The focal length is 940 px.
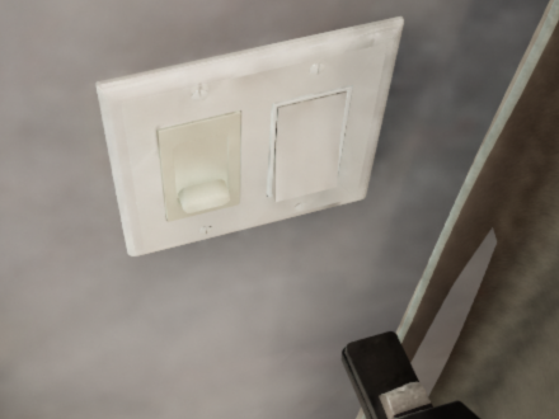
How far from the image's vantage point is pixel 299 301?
21.20 inches

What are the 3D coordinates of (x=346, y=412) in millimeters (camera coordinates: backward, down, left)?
(-737, 158, -52)

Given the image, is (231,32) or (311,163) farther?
(311,163)

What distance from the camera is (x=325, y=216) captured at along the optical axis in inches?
18.31

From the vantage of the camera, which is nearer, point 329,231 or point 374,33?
point 374,33

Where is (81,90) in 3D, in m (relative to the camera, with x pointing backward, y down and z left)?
(-0.333, -0.042, 0.070)

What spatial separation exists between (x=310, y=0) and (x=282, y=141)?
2.85 inches

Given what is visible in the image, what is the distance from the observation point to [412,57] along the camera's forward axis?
0.378 m

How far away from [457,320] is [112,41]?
0.396 m

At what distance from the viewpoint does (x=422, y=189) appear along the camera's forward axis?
1.552 feet

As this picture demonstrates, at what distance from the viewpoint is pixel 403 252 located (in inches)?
20.73

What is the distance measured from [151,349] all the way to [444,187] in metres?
0.188

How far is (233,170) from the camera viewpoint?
39.3cm

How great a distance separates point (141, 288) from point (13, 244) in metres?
0.085

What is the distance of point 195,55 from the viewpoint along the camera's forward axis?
0.336 meters

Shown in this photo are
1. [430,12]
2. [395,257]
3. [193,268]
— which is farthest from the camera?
[395,257]

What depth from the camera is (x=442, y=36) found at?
0.372 meters
